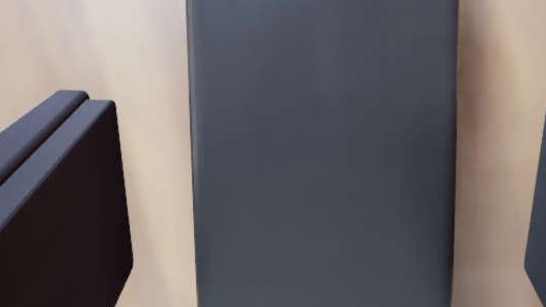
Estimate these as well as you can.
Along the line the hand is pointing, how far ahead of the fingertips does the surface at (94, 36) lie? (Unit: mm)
44 mm
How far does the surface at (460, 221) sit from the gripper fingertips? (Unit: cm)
5.1 cm
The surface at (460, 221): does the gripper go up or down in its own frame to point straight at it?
Down
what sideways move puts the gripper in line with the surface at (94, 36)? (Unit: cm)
Left: 4.1 cm
